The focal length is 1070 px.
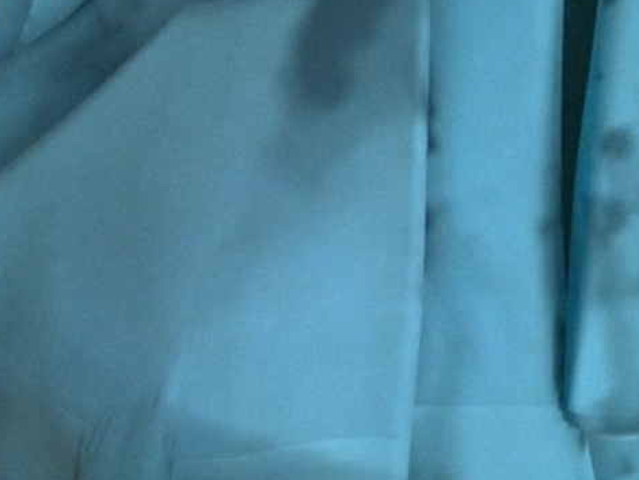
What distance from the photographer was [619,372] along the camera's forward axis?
0.09 meters

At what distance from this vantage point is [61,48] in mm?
120

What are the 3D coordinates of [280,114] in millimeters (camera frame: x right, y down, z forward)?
(-3, -11, 91)

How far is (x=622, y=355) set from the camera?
0.09 metres

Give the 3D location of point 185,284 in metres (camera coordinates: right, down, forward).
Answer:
(-0.011, 0.004, 0.088)

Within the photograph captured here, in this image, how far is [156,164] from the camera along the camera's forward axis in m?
0.10

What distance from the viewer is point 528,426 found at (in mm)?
95

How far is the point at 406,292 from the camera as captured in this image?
86mm

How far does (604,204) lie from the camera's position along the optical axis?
0.09 meters

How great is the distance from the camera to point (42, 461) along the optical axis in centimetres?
9.2

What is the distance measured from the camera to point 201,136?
9.5cm

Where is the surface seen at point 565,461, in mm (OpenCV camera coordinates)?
(22, 20, 98)

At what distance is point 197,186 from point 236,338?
1.6 cm

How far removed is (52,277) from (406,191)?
0.03 m
